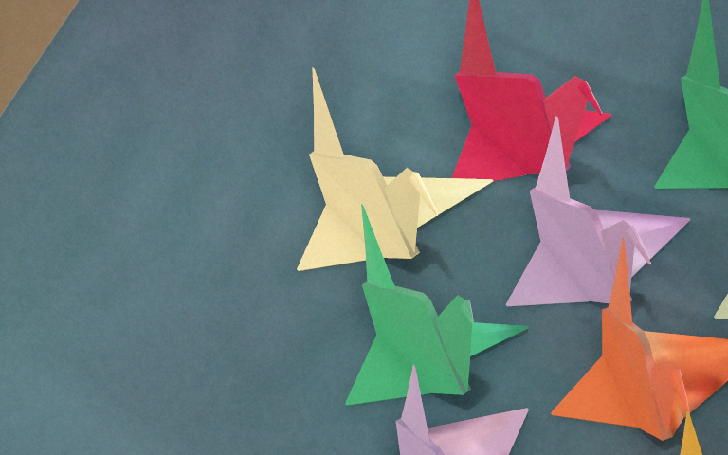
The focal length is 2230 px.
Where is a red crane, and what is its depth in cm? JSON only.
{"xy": [487, 151], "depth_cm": 58.6}
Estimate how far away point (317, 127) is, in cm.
56.2
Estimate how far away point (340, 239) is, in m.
0.57
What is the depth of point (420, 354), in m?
0.55
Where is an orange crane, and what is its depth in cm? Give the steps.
Location: (667, 388)
Edge pixels: (602, 332), (725, 382)
Size in pixels = sqrt((725 - 602)^2 + (382 - 332)^2) = 133 px
Actual size ≈ 3.2 cm
Distance = focal length * actual size / size in pixels = 2230 * 3.2 / 133 = 53.7 cm
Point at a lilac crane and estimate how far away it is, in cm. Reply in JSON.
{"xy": [578, 270], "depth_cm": 56.1}
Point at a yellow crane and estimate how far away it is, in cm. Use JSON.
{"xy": [688, 441], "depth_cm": 50.6}
